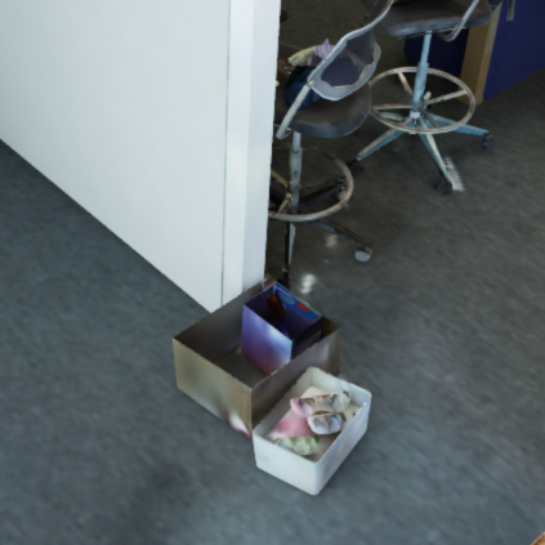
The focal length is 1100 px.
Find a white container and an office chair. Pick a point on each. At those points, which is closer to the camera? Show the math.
White container: at (287, 454), depth ≈ 358.9 cm
Office chair: at (340, 111), depth ≈ 404.9 cm
Compare the depths: 358.9 < 404.9
Closer to the camera: white container
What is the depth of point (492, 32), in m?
5.17
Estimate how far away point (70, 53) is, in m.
4.18
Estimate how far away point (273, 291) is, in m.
4.05
